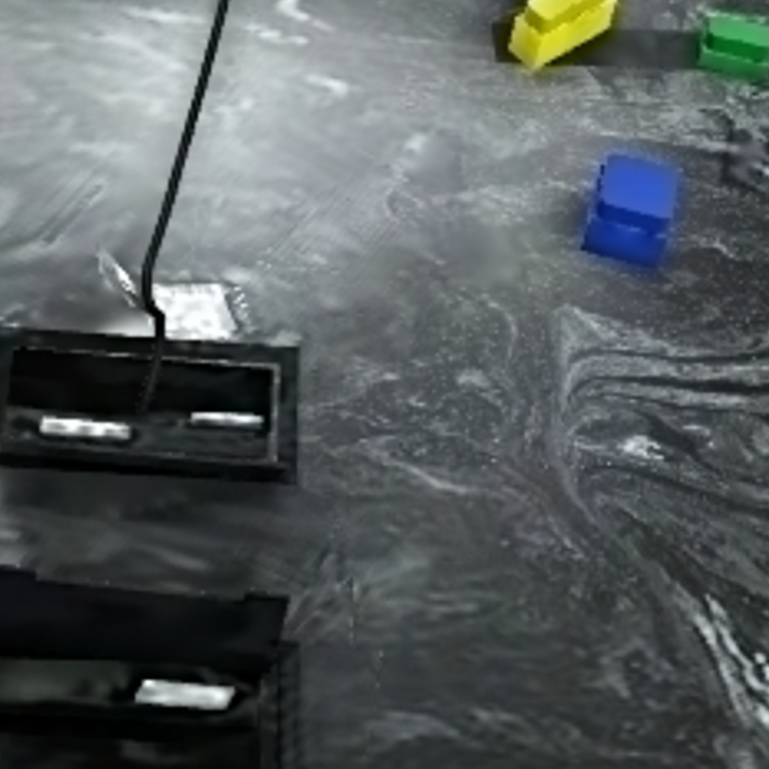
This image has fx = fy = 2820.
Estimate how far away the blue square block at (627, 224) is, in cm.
222.8
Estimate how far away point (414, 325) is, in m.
2.137
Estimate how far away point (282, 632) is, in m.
1.909
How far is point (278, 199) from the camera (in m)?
2.201
